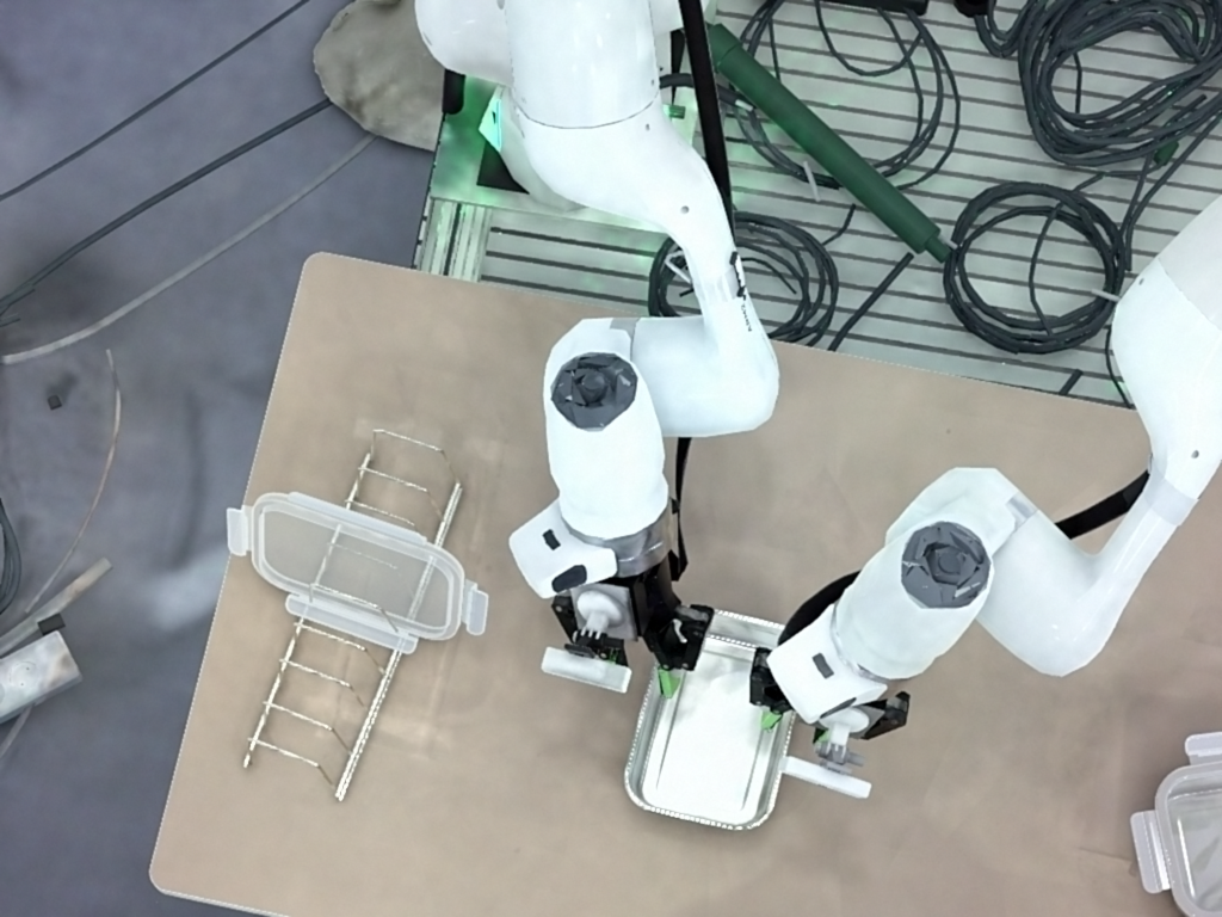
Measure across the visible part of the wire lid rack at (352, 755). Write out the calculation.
Actual span: about 9.2 cm
Edge pixels: (272, 689), (371, 729)
Apparent span = sqrt((371 - 272)^2 + (729 - 689)^2) = 107 px
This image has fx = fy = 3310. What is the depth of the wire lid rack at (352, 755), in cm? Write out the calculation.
Depth = focal length * actual span / apparent span = 3310 * 9.2 / 107 = 284.6 cm
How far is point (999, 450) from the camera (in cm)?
294.3
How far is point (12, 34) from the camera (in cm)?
407.6
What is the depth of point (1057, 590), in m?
2.551
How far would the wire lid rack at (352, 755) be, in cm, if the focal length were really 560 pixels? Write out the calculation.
Depth = focal length * actual span / apparent span = 560 * 9.2 / 107 = 48.1 cm
